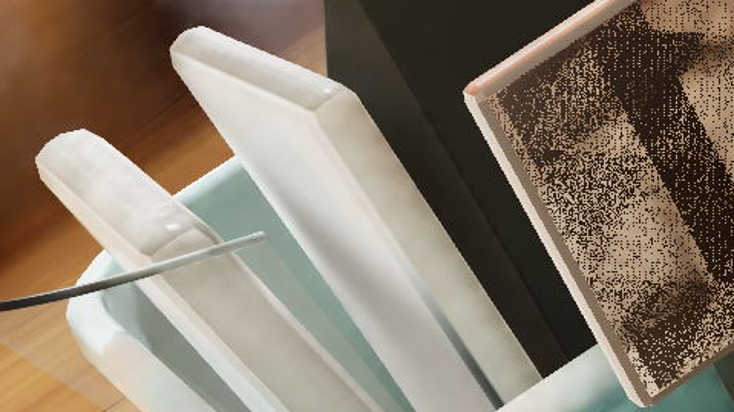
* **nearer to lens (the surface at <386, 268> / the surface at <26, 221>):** The surface at <386, 268>.
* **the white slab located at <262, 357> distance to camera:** 1.1 meters.
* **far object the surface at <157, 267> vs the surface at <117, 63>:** The surface at <117, 63>.
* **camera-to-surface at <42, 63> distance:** 2.2 meters.
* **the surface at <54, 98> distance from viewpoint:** 2.1 meters.
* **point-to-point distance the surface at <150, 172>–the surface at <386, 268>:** 0.8 meters.
